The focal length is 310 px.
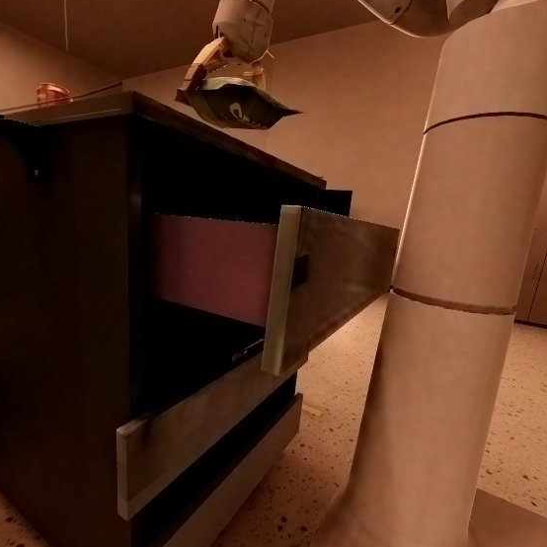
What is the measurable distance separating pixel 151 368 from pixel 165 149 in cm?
54.0

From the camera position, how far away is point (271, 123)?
0.543 metres

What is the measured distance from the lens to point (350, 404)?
4.433 ft

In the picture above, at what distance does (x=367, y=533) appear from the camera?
443mm

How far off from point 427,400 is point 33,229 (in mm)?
621

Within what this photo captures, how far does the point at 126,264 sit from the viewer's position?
0.380 meters

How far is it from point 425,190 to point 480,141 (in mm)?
72

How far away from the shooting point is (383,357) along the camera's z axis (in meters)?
0.454

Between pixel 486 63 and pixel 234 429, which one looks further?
pixel 234 429

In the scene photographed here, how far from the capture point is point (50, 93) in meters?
0.673

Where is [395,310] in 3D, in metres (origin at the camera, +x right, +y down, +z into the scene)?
(0.169, 0.055, 0.440)

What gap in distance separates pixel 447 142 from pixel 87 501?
75.9 centimetres

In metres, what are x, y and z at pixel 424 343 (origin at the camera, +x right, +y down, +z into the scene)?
(0.191, 0.092, 0.402)

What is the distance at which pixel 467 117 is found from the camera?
0.380 m

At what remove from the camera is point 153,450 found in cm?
42.8

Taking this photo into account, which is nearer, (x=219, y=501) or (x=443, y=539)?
(x=443, y=539)

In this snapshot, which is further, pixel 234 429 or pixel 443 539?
pixel 234 429
